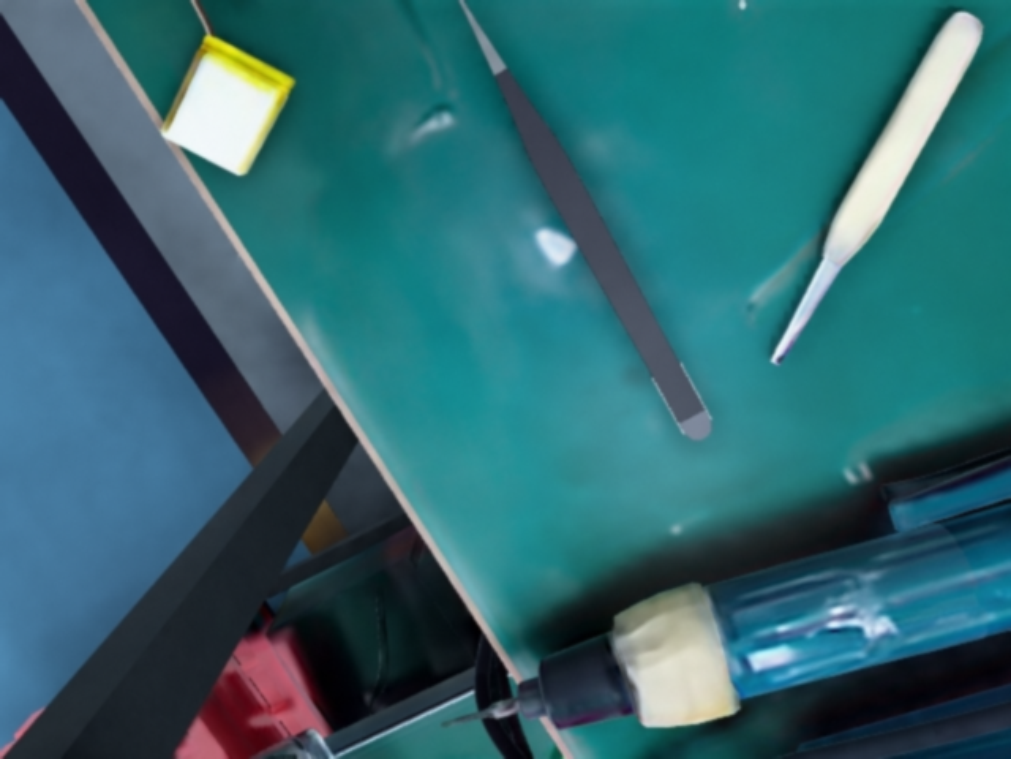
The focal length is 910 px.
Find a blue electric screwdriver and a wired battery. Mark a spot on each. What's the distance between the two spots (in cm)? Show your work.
Blue electric screwdriver: at (724, 626), depth: about 23.6 cm
Wired battery: at (204, 120), depth: about 23.3 cm
Difference across the image: about 18.7 cm
Depth difference = 23.6 - 23.3 = 0.3 cm
Straight-line distance = sqrt(difference across the image^2 + depth difference^2) = sqrt(18.7^2 + 0.3^2) = 18.7 cm
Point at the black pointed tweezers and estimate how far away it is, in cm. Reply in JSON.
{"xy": [680, 388], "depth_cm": 24.8}
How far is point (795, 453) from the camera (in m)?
0.256
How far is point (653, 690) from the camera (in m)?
0.234
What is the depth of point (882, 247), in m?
0.241
